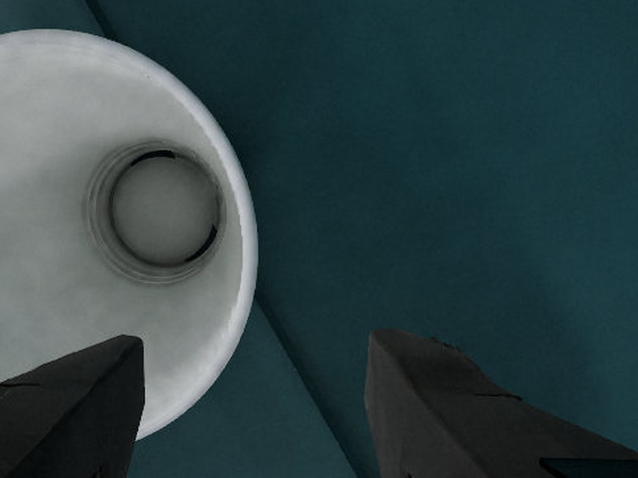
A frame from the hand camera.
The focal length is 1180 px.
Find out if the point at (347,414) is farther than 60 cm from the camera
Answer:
Nope
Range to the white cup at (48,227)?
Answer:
Roughly 28.0 cm from the viewpoint.
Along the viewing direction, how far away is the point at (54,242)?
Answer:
Approximately 28.1 cm.
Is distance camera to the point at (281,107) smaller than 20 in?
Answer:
Yep
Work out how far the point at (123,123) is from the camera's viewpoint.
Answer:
Around 27.5 cm.
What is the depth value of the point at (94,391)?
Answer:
The depth is 13.6 cm.
